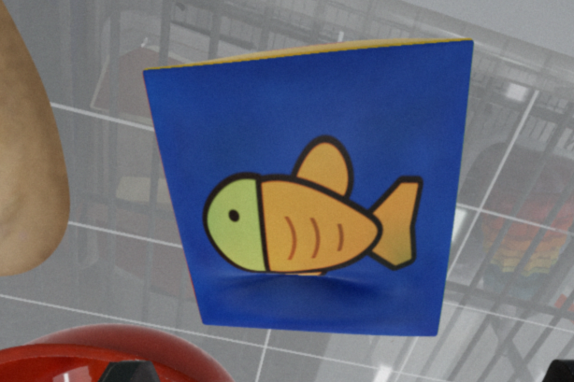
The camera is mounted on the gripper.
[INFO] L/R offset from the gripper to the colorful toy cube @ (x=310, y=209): 10 millimeters to the left
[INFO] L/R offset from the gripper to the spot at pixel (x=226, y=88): 29 millimeters to the left
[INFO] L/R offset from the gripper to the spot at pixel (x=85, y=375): 160 millimeters to the left
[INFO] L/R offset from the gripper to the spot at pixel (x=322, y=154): 7 millimeters to the left
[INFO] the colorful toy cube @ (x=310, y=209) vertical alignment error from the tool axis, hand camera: 31 millimeters up
